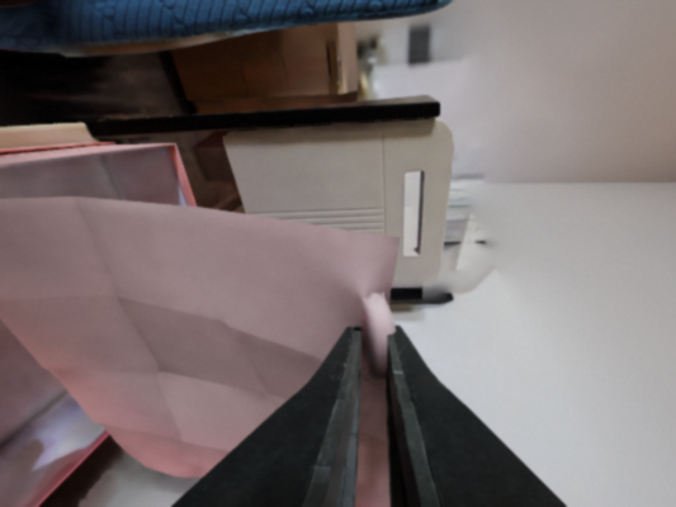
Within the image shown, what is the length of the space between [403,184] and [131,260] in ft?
1.125

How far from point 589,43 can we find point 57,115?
166.5cm

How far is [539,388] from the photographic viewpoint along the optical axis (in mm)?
407

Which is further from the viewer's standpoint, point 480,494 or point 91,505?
point 91,505

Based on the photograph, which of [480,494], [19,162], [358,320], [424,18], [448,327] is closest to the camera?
[480,494]

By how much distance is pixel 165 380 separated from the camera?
0.760ft

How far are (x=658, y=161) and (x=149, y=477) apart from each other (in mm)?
1823

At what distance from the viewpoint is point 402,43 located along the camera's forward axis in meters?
1.050

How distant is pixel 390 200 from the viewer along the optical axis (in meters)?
0.428

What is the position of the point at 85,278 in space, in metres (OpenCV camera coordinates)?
(-0.166, 0.017, 0.202)

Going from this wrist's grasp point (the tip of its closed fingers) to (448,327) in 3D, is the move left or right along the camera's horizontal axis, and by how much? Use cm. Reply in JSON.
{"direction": "right", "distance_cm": 21.7}

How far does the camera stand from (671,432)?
33.0cm

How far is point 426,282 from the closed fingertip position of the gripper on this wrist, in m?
0.425

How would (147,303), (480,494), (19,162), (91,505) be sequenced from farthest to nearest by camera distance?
(91,505), (19,162), (147,303), (480,494)

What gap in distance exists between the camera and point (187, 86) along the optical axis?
1026 mm

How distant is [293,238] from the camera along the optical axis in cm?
10.6

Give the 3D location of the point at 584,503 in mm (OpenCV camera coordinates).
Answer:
(290, 293, 291)

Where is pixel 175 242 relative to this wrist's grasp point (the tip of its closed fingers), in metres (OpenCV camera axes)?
(-0.094, -0.037, 0.050)

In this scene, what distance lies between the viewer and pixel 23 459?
0.328 metres

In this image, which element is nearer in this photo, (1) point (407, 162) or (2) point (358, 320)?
(2) point (358, 320)

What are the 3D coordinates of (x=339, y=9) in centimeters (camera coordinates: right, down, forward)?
(0.5, -28.5, 32.0)

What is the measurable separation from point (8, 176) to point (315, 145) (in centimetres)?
34.6

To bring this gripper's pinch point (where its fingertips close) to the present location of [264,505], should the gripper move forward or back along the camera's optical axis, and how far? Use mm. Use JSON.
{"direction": "back", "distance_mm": 62}

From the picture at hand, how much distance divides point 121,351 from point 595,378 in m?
0.629

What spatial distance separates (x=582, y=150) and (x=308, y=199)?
1.306 meters

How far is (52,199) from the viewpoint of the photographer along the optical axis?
0.592 ft

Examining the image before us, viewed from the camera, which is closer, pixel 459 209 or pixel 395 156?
pixel 395 156
